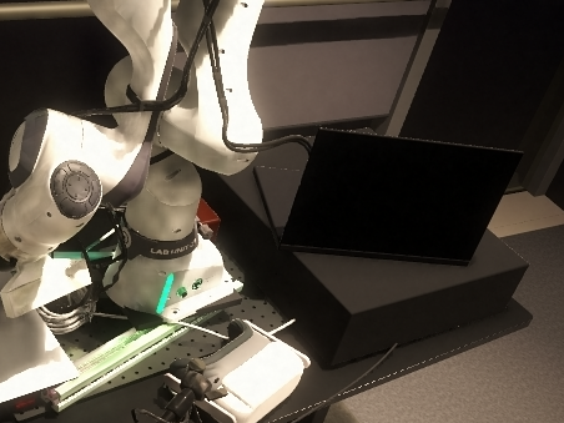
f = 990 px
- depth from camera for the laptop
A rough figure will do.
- As far as I can tell, the laptop is 5ft from the camera.
